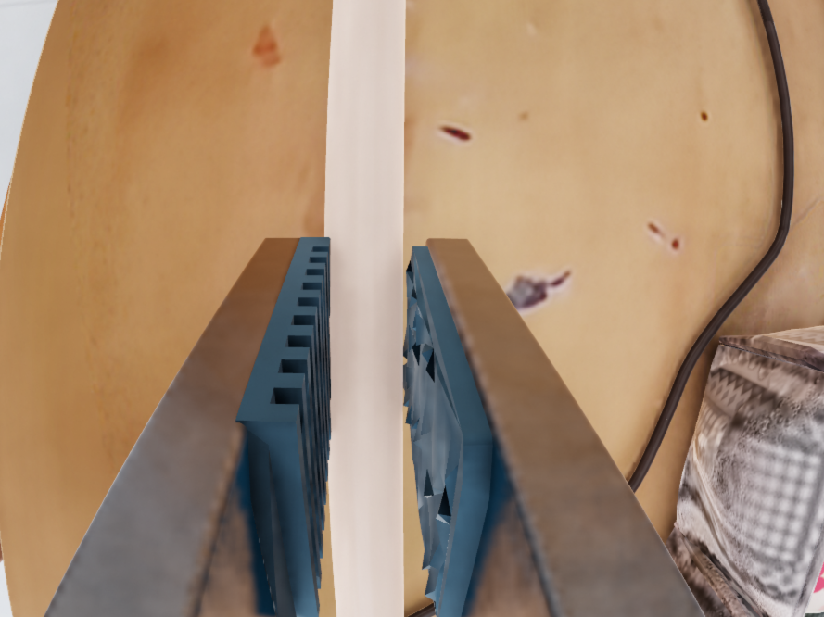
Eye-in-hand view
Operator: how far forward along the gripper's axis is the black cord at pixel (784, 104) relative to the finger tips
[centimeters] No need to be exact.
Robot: About 7 centimeters, forward only.
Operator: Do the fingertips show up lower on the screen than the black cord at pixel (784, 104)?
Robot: Yes.
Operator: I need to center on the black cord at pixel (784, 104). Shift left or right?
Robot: Right, as far as I can tell.
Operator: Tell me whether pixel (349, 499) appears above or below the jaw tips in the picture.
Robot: In the picture, pixel (349, 499) is below the jaw tips.
